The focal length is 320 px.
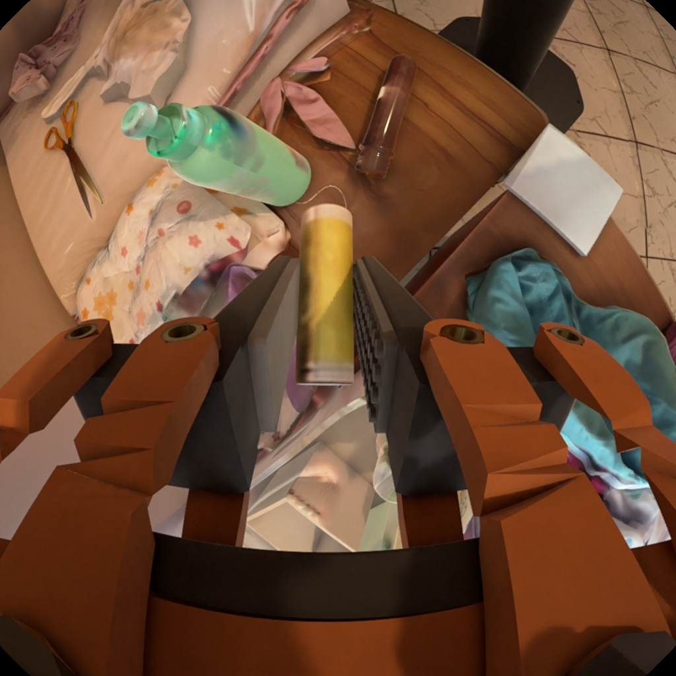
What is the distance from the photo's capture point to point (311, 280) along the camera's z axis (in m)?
0.098

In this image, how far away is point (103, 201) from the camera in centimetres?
26.8

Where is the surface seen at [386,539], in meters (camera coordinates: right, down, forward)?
(0.045, 0.189, 0.251)

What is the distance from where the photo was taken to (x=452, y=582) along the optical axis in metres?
0.015

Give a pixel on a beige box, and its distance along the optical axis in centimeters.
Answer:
(321,518), 23.1 centimeters

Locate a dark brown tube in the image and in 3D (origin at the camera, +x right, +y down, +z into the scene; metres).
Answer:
(377,130), at (0.033, -0.173, 0.221)

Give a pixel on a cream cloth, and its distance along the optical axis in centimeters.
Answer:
(129, 53), 18.5 centimeters

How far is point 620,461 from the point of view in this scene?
4.83 inches

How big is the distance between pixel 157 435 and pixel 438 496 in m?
0.044

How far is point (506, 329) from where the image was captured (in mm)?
191

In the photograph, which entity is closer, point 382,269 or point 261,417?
point 261,417

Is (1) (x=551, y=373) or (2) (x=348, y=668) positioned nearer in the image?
(2) (x=348, y=668)

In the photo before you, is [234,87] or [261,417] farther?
[234,87]

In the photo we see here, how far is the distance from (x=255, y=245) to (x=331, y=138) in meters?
0.122

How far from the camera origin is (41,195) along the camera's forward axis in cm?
27.7

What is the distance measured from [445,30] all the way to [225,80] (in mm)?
861

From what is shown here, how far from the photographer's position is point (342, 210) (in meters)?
0.104

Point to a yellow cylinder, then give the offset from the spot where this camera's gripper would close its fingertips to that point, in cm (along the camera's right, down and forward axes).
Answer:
[324,357], offset (0.0, 2.3, -1.4)

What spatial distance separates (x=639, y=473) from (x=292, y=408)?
283mm

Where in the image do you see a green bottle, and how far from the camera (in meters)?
(267, 166), 0.197 meters

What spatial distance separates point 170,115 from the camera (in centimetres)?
12.3

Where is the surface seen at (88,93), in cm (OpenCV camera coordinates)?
(-36.5, -35.8, 25.5)
